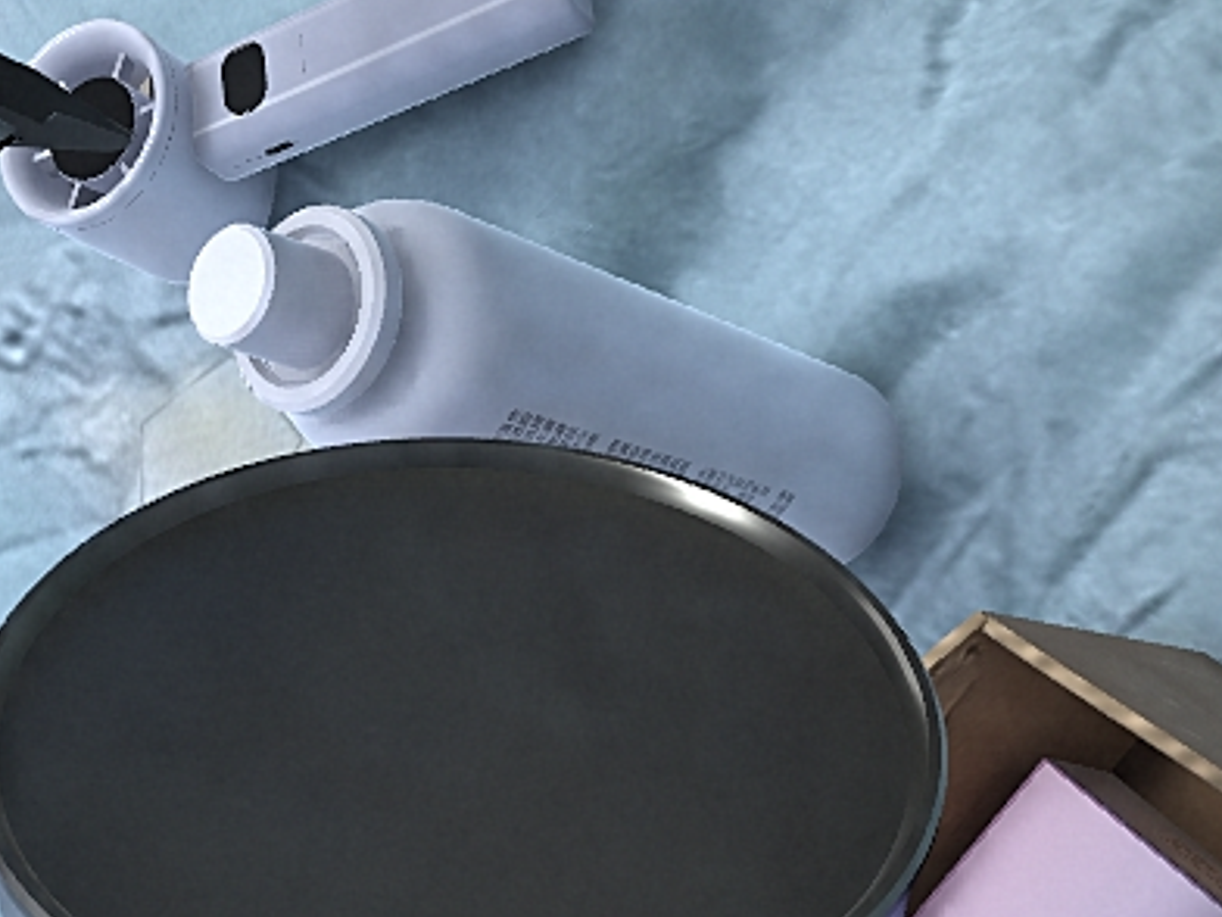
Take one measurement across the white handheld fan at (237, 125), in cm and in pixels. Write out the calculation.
True size ≈ 15.8 cm
Edge pixels: (6, 187), (589, 32)
Apparent size = sqrt((589 - 6)^2 + (187 - 32)^2) = 603 px
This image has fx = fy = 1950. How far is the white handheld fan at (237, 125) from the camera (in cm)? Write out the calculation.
Depth = focal length * true size / apparent size = 1950 * 15.8 / 603 = 51.1 cm
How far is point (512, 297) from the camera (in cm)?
30.2
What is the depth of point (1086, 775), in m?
0.347
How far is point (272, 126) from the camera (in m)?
0.489
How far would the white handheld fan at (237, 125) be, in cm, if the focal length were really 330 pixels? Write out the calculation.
Depth = focal length * true size / apparent size = 330 * 15.8 / 603 = 8.6 cm
